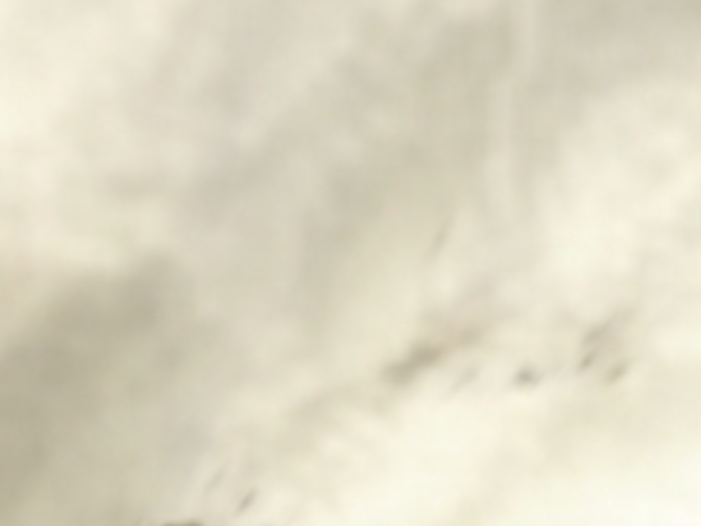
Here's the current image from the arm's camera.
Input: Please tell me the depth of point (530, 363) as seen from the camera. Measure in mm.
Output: 106 millimetres
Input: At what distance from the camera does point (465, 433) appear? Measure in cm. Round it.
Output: 10 centimetres
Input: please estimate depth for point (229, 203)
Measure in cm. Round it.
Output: 9 centimetres
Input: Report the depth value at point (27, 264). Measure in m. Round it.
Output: 0.09 metres
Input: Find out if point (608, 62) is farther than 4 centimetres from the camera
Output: Yes
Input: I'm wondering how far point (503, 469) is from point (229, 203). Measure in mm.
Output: 23 millimetres
